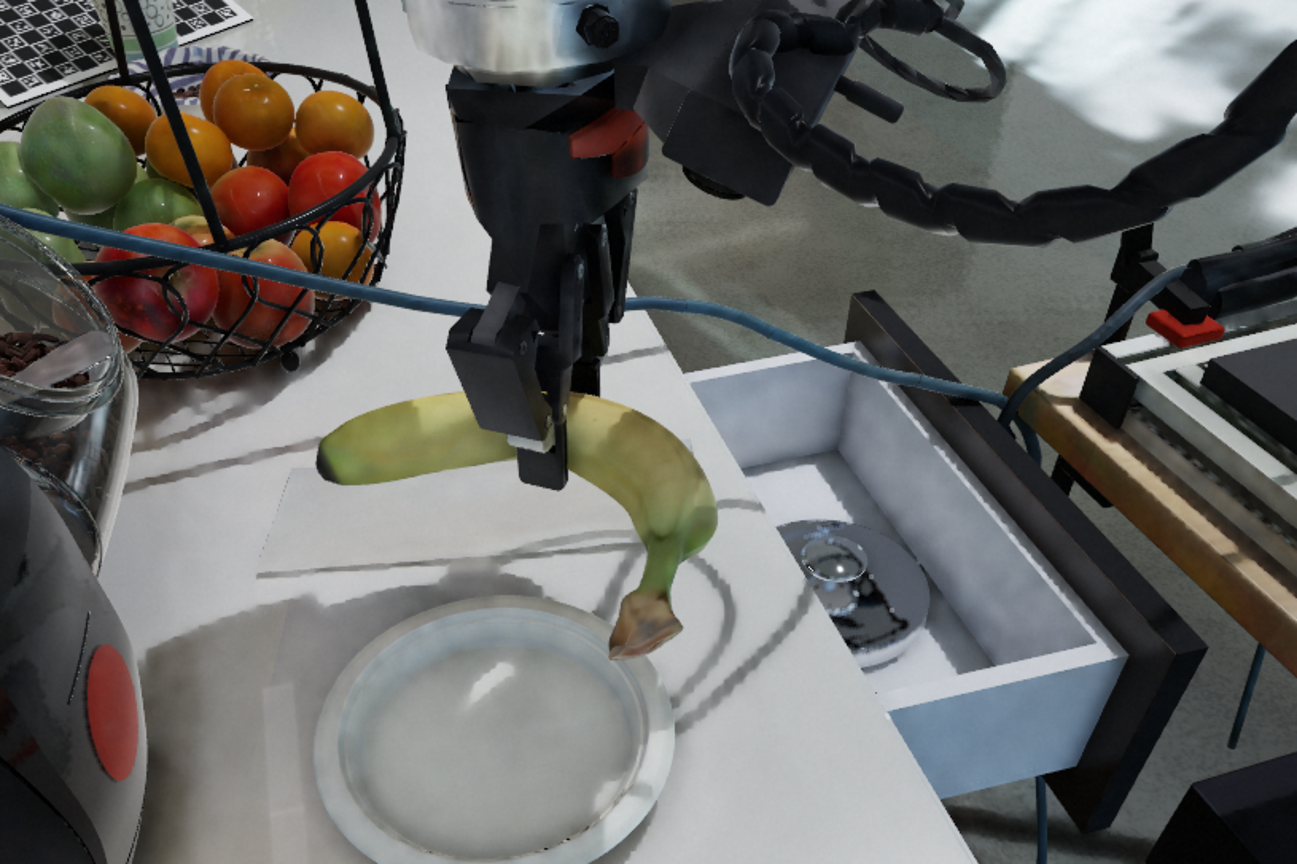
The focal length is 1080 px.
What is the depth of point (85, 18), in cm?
114.7
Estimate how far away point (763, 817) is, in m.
0.43
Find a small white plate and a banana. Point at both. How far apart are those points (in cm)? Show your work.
Small white plate: at (506, 727), depth ≈ 46.9 cm
Banana: at (626, 457), depth ≈ 44.5 cm
Difference in the image plane ≈ 12.5 cm
Depth difference = 46.9 − 44.5 = 2.4 cm
Distance = √(difference in the image plane² + depth difference²) = √(12.5² + 2.4²) = 12.7 cm
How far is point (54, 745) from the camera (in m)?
0.35
